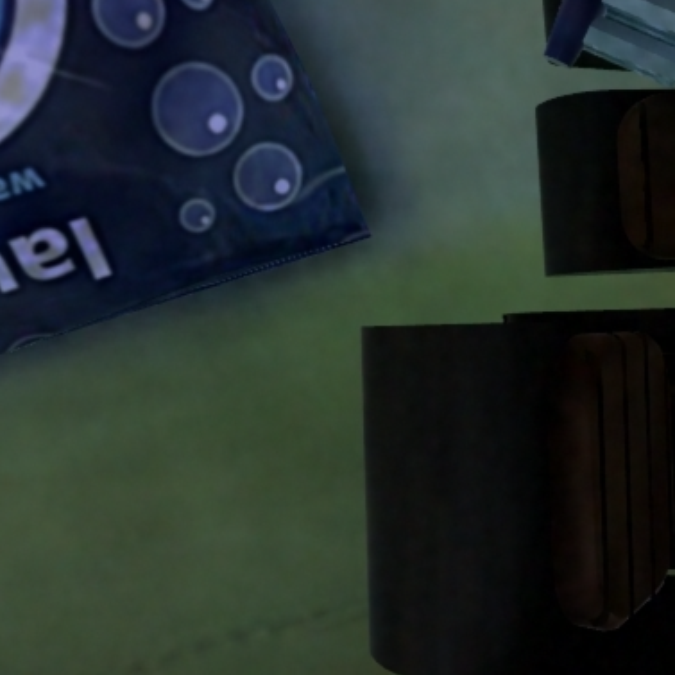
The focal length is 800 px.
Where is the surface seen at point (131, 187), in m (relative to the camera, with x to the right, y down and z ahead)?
(-0.046, -0.034, 0.181)

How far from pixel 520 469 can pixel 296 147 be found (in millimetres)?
158

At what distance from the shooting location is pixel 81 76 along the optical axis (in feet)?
0.54

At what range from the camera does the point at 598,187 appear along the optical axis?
0.08 meters

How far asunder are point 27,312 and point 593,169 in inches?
5.91

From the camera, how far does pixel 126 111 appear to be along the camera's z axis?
0.17 metres

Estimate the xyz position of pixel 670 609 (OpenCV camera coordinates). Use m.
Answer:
(0.027, 0.022, 0.064)

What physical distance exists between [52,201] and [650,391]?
0.504 feet

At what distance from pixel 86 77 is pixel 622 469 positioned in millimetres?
149

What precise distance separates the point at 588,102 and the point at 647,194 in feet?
0.04

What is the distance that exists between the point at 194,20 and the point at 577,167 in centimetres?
11.2

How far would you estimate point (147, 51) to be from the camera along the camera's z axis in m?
0.17

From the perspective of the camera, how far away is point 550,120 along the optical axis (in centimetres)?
8.7

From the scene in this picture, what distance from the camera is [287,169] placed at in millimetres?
192

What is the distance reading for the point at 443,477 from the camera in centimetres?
4.3

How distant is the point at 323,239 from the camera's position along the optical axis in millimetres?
204

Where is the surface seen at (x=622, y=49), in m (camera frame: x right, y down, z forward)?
(0.027, -0.027, 0.073)

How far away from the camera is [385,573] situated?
0.149ft
